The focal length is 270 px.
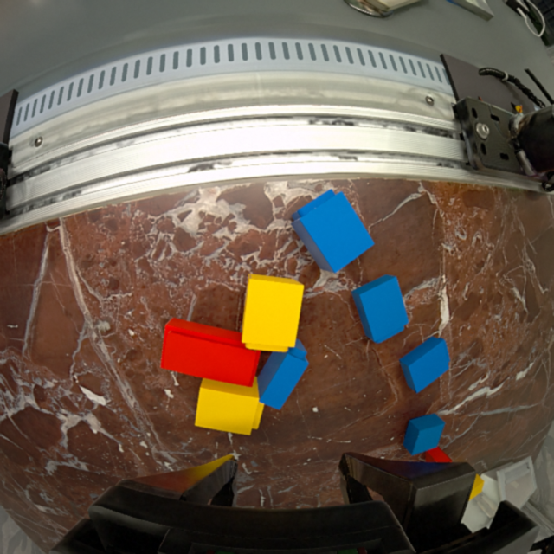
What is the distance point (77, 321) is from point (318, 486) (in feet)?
0.882

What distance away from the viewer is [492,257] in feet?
0.688

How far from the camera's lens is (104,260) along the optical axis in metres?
0.169

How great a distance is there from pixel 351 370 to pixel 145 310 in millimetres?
162

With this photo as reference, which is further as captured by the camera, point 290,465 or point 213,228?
point 290,465

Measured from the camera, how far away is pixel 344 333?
0.644 feet

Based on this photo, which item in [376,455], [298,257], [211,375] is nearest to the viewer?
[211,375]

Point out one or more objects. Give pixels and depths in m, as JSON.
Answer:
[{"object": "red long toy brick", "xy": [202, 357], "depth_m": 0.162}, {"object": "narrow blue toy brick", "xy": [269, 382], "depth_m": 0.162}, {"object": "yellow toy brick", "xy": [212, 407], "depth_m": 0.158}]

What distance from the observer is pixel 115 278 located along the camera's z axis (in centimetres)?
17.2

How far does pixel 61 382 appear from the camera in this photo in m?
0.173

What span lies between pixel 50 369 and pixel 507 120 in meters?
0.502

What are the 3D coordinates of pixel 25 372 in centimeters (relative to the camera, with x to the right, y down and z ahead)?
(-24.0, 9.1, 16.7)

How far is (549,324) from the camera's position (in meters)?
0.239

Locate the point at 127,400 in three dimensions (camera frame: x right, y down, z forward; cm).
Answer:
(-12.2, 10.1, 18.2)

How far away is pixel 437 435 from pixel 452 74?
35.6cm

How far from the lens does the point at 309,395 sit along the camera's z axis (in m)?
0.199

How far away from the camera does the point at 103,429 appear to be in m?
0.182

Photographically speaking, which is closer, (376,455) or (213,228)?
(213,228)
